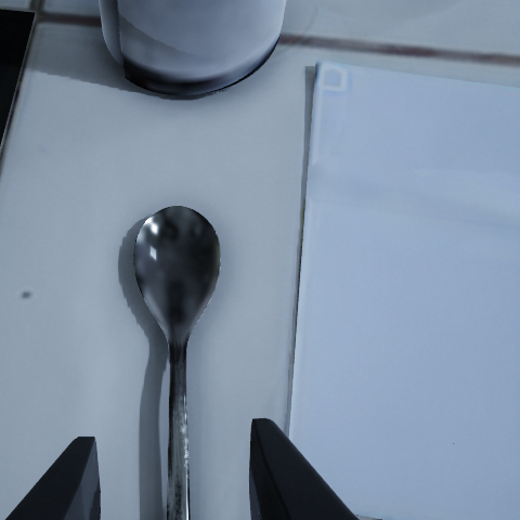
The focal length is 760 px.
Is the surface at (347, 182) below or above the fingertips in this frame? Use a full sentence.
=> In the frame, the surface at (347, 182) is above the fingertips.
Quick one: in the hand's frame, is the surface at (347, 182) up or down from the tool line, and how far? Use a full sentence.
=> For the arm to point straight at the surface at (347, 182), its up/down shift in the gripper frame is 1.1 centimetres down.
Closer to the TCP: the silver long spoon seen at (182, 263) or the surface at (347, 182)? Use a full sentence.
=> Of the two candidates, the silver long spoon seen at (182, 263) and the surface at (347, 182), the one nearest the TCP is the silver long spoon seen at (182, 263).
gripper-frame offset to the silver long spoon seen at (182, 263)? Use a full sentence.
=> Measured from the fingertips in the gripper frame, the silver long spoon seen at (182, 263) lies 0.2 centimetres right, 2.8 centimetres down and 11.4 centimetres forward.
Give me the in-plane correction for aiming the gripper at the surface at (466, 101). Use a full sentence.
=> Centering the claw on the surface at (466, 101) means moving it 9.8 centimetres right and 0.9 centimetres up.
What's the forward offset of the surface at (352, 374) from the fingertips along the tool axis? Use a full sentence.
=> Looking down the gripper's axis, the fingertips are behind the surface at (352, 374) by 8.7 centimetres.
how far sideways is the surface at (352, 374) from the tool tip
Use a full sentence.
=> Centering the tool tip on the surface at (352, 374) calls for a sideways translation of 5.1 centimetres right.
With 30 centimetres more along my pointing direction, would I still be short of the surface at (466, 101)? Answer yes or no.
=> no
